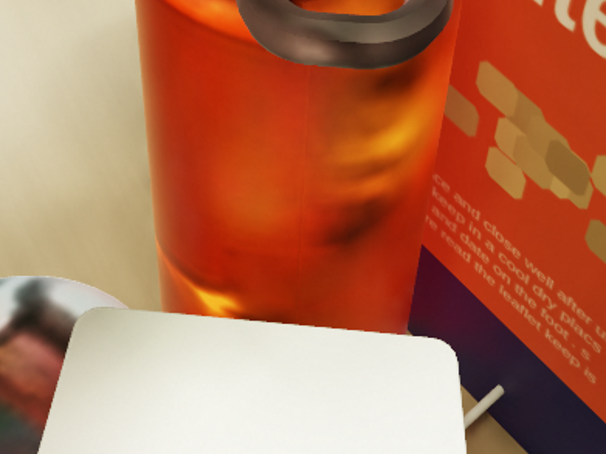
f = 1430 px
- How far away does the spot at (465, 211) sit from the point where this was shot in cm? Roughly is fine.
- Depth: 45 centimetres.
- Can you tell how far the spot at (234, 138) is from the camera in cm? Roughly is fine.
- Looks like 35 centimetres.
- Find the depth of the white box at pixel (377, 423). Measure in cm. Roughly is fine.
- It's about 35 centimetres away.
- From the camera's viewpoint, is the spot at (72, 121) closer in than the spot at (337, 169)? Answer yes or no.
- No.
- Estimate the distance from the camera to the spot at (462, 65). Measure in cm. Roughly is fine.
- That's 41 centimetres.
